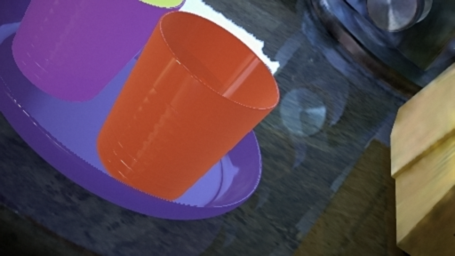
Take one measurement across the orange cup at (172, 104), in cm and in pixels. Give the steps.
Actual size ≈ 6.7 cm
Endpoints: (127, 79), (239, 141)
Apparent size = √((239 − 127)² + (141 − 79)²) = 128 px
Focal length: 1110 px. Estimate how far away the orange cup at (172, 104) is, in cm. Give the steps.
Depth = focal length × actual size / apparent size = 1110 × 6.7 / 128 = 58.1 cm
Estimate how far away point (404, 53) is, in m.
0.97
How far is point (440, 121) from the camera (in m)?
0.78
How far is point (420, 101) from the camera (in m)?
0.85
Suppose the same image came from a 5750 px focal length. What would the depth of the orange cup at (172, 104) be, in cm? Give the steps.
Depth = focal length × actual size / apparent size = 5750 × 6.7 / 128 = 301.0 cm
